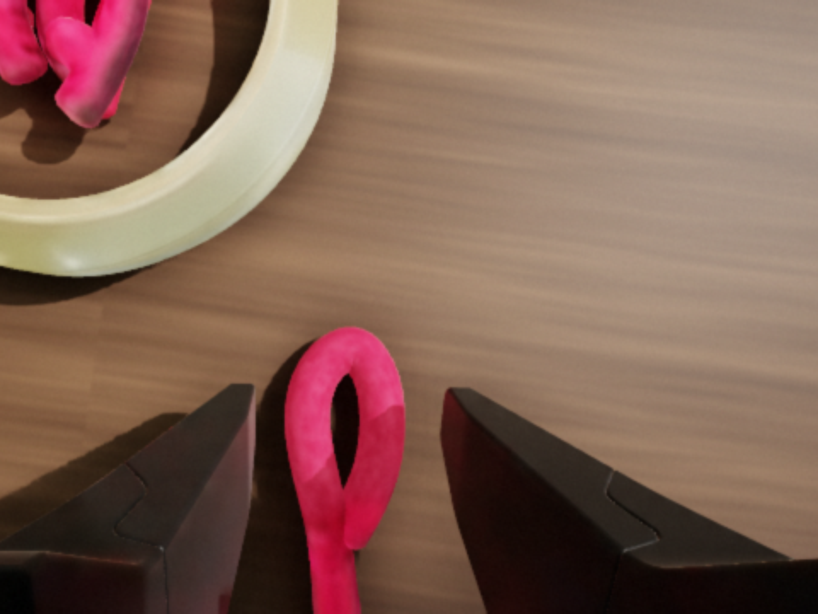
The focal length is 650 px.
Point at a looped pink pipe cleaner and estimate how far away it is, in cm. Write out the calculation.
Pixel: (333, 527)
Edge pixels: (291, 470), (398, 470)
Size in the image = 398 - 291 = 107 px
Real size ~ 1.9 cm
Depth = focal length * real size / size in the image = 650 * 1.9 / 107 = 11.5 cm
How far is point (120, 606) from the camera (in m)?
0.048
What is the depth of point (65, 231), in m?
0.111
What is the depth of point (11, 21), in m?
0.112
